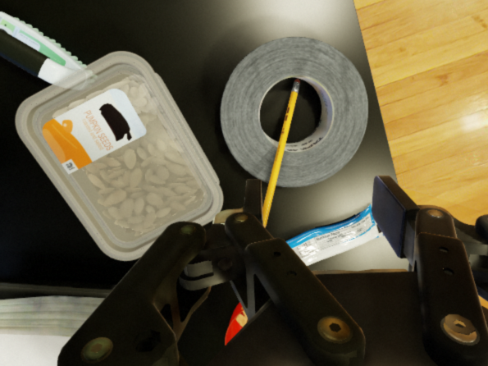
How should I move, left or right, to get my gripper in line with the clear plastic container at (92, 123)? Reply in plain English. I'd say left.
What's the move from fingertips to the point at (253, 107), per gripper axis? Reply in plain English. Go 1.4 inches to the left, 0.2 inches up and 7.5 inches forward.
Should the hand be moved left or right to match up with the point at (241, 164)? Reply in plain English. Left, that's it.
Distance of the point at (18, 57) from the gripper fingertips? Reply in plain English. Distance is 11.9 inches.
What's the horizontal offset of the pencil at (280, 153) from the tool tip in this view? Reply in plain English. That's 0.3 inches to the left.
Along the approach direction, how far is the pencil at (280, 153) past the fingertips? Reply in plain English. I'd say 7.0 inches.
